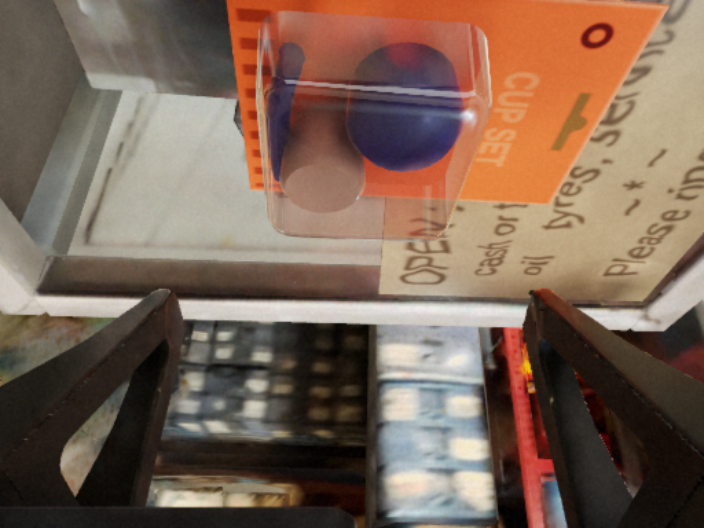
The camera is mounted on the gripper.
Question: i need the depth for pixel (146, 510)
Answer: About 6.6 centimetres from the camera.

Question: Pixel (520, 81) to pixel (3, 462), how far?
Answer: 16.1 centimetres or so.

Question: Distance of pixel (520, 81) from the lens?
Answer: Around 16.9 centimetres.

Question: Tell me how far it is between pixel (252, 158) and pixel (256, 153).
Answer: I'd say 0.3 centimetres.

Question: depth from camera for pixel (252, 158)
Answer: Roughly 19.8 centimetres.

